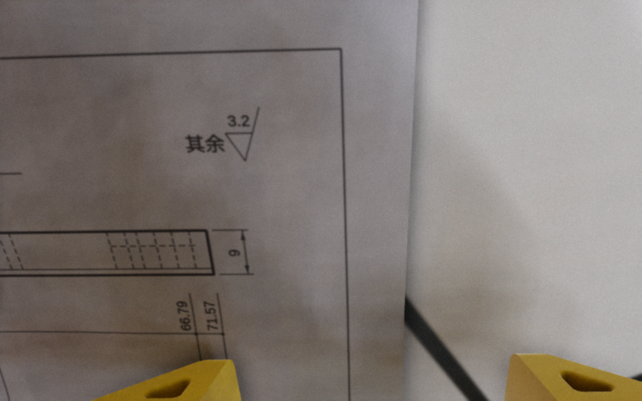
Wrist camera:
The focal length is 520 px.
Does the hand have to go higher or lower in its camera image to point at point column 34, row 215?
In the camera picture, the jaws need to travel toward point column 34, row 215 by going up.
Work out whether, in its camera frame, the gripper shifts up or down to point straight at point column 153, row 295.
To aim directly at point column 153, row 295, the end effector must shift, in its own camera frame, up.
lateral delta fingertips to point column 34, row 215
To line the gripper up with point column 34, row 215, it needs to move 56 mm to the left.
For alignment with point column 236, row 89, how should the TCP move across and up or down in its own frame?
Centering the claw on point column 236, row 89 means moving it 21 mm to the left and 49 mm up.
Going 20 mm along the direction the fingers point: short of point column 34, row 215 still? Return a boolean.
False
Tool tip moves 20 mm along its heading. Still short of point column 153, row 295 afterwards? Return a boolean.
False
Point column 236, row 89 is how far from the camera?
Point column 236, row 89 appears at a camera distance of 74 mm.
